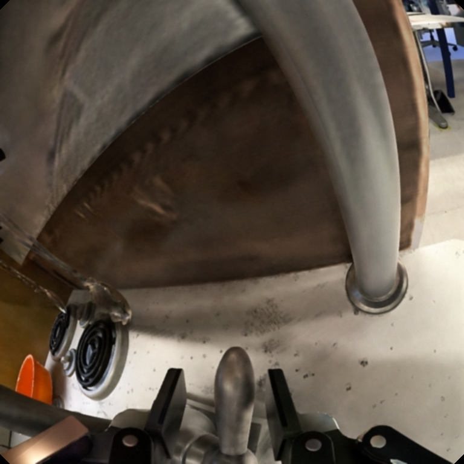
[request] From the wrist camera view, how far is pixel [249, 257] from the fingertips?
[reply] 0.092 m
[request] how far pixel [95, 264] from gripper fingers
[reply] 0.235 m
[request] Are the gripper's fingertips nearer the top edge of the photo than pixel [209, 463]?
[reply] Yes
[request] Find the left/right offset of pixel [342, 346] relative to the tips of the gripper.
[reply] Right 0.070 m
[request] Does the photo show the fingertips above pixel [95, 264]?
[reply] No
